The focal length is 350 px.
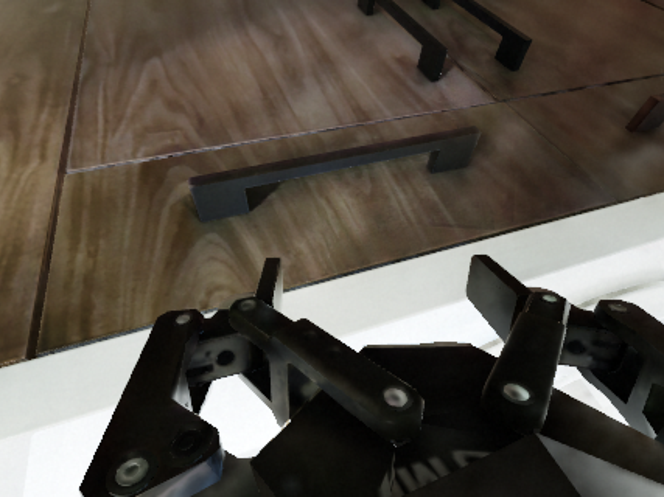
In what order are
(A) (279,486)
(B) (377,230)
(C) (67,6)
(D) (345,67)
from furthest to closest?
(C) (67,6) → (D) (345,67) → (B) (377,230) → (A) (279,486)

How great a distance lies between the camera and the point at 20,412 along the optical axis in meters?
0.169

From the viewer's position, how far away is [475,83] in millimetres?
396

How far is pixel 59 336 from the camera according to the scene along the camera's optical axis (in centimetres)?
19.4

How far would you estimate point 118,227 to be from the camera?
24.3 cm

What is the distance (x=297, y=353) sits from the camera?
0.283ft

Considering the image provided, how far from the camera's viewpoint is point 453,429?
74mm

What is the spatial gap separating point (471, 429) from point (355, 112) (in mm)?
321

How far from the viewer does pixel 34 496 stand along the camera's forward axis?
244mm

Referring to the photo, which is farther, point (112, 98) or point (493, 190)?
point (112, 98)

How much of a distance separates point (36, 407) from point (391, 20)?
1.793ft

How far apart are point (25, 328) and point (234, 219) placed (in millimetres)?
134

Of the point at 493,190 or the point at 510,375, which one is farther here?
the point at 493,190

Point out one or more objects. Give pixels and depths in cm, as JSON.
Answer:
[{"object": "drawer", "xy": [408, 171], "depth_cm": 29.3}]

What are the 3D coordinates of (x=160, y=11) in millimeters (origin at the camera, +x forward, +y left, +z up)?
(467, 227, 315)

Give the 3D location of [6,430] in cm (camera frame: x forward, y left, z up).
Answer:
(16.4, 15.2, -8.5)

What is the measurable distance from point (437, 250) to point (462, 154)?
0.305 feet

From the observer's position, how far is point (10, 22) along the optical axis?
0.430 meters
